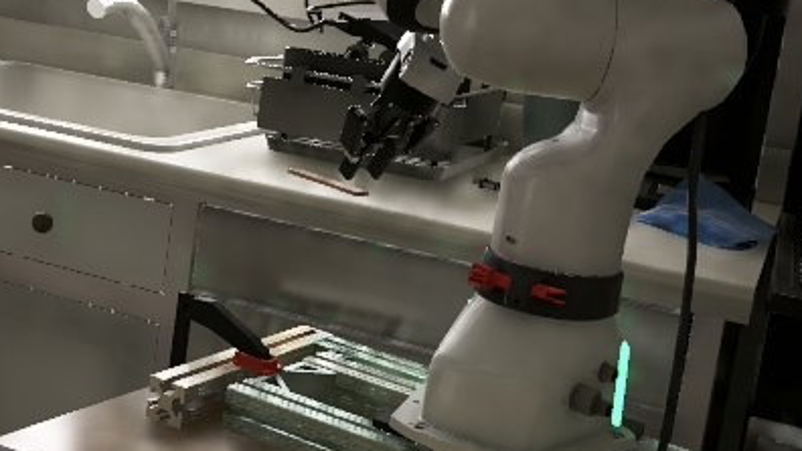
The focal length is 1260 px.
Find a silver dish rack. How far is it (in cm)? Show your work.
Position in the image: (278, 108)
Opposite edges: (303, 137), (312, 84)
Apparent size = sqrt((312 - 303)**2 + (137 - 84)**2) = 54 px
True size ~ 7.5 cm
Depth = focal length * true size / apparent size = 1260 * 7.5 / 54 = 175.0 cm
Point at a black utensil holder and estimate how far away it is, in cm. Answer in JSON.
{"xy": [308, 63], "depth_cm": 177.0}
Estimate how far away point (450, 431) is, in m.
1.001
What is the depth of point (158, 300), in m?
1.672
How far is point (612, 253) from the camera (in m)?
1.043
